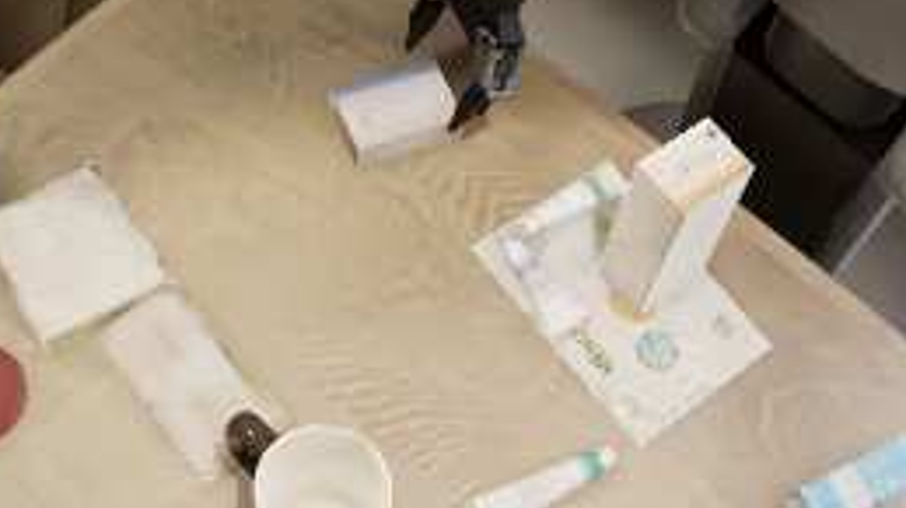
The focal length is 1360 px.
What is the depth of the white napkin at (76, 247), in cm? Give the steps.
Real span ≈ 11.4 cm
Opposite edges: (9, 286), (128, 218)
Span in pixels = √((128 − 9)² + (286 − 218)²) = 137 px
Distance from the camera = focal length × real span ÷ span in pixels = 1360 × 11.4 ÷ 137 = 113.2 cm
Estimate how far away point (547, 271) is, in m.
1.101
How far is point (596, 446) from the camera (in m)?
1.052
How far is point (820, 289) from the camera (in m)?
1.123
